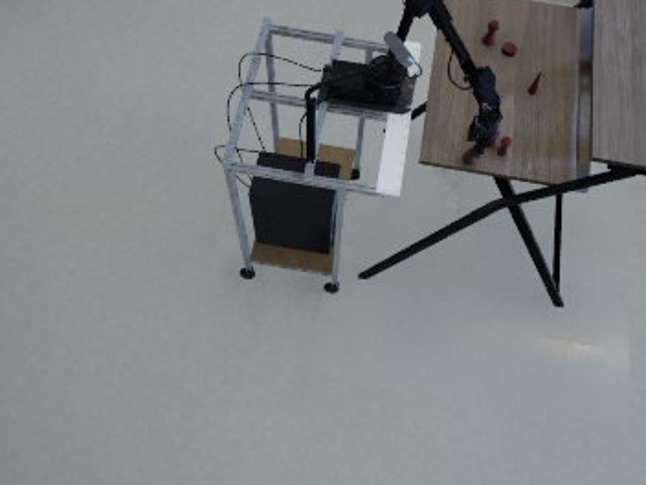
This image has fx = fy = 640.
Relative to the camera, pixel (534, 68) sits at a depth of 181 centimeters.
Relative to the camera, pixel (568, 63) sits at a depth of 183 centimeters.
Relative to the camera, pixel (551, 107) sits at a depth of 175 centimeters.
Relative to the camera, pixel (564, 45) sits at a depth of 186 centimeters.
